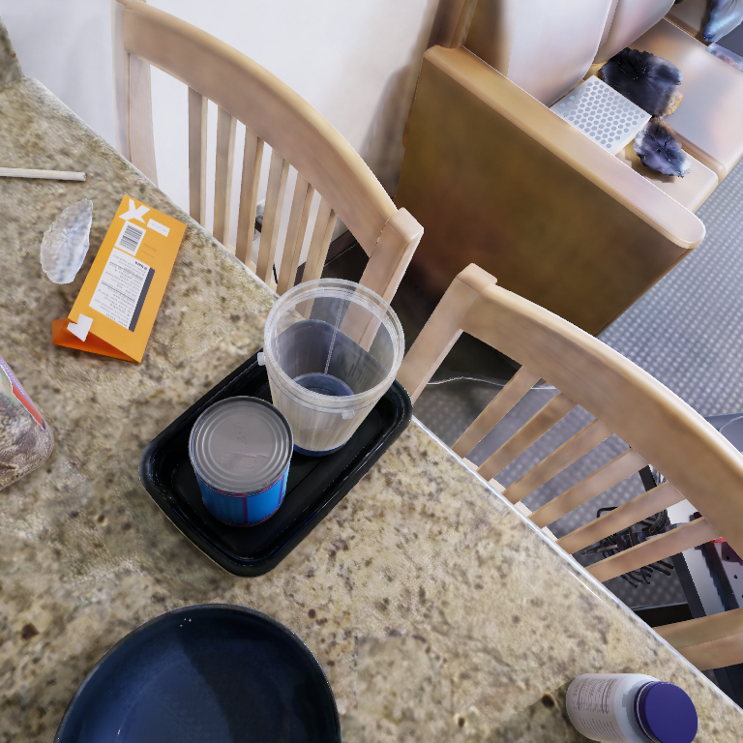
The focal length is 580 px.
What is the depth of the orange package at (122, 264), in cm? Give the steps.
Real span ≈ 16.0 cm
Edge pixels: (92, 352), (143, 203)
Apparent span = sqrt((143 - 92)^2 + (352 - 203)^2) = 157 px
Distance from the camera = focal length * real span / apparent span = 580 * 16.0 / 157 = 59.1 cm
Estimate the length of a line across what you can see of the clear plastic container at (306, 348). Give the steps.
Real span ≈ 9.7 cm
Edge pixels: (267, 318), (376, 403)
Apparent span = sqrt((376 - 267)^2 + (403 - 318)^2) = 138 px
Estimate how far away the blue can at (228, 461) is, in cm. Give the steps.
Real span ≈ 6.8 cm
Edge pixels: (190, 461), (289, 461)
Apparent span = 289 - 190 = 99 px
Distance from the camera = focal length * real span / apparent span = 580 * 6.8 / 99 = 39.8 cm
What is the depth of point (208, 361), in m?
0.565
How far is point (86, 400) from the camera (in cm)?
52.7
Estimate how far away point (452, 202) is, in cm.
152.2
